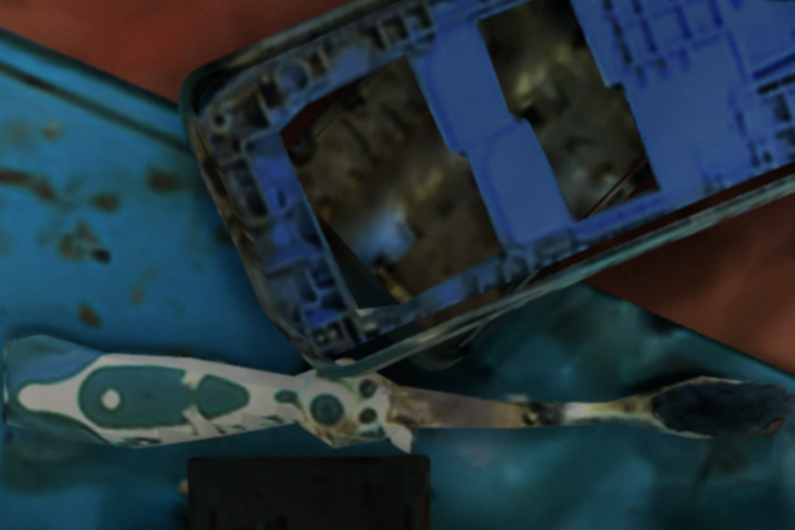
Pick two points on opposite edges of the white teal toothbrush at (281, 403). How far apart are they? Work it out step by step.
Actual span ≈ 14.8 cm
Opposite edges: (3, 386), (775, 434)
Apparent span = √((775 − 3)² + (434 − 386)²) = 773 px
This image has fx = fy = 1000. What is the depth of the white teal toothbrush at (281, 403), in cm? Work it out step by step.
Distance from the camera = focal length × actual span ÷ apparent span = 1000 × 14.8 ÷ 773 = 19.1 cm
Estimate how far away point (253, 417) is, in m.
0.188
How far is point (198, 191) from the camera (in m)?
0.189
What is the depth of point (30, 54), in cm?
18.5
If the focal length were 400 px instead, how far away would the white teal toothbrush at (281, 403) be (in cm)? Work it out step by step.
Distance from the camera = focal length × actual span ÷ apparent span = 400 × 14.8 ÷ 773 = 7.7 cm
